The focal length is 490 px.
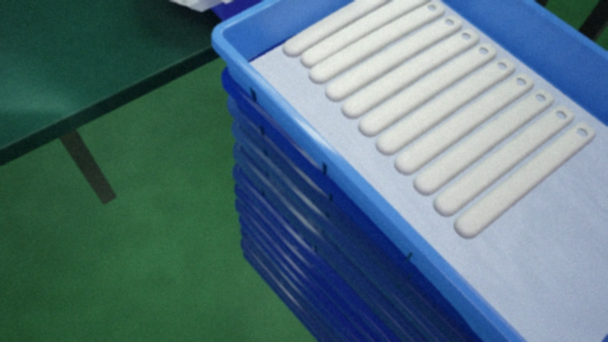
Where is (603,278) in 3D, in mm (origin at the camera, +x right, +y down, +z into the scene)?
(322, 115, 528)

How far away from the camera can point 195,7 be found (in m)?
0.645

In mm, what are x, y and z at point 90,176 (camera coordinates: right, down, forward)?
(-523, 13, 1208)

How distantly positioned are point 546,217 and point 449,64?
9.10 inches

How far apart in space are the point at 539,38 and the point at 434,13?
0.477ft

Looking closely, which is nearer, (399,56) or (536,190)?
(536,190)

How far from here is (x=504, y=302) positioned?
0.508 meters

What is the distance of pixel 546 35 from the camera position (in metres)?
0.642

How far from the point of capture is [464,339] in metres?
0.550

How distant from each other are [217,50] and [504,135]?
1.182ft

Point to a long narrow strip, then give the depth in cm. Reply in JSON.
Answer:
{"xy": [346, 14], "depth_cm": 68.8}

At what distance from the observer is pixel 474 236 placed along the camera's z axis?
540 millimetres

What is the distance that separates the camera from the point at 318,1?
2.195 ft

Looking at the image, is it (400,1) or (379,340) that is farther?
(379,340)

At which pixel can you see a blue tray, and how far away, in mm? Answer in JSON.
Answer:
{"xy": [279, 24], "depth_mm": 646}

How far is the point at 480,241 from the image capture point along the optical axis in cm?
54.1

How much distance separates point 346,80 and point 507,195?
240 mm

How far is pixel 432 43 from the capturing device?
678 mm

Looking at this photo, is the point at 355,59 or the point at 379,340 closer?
the point at 355,59
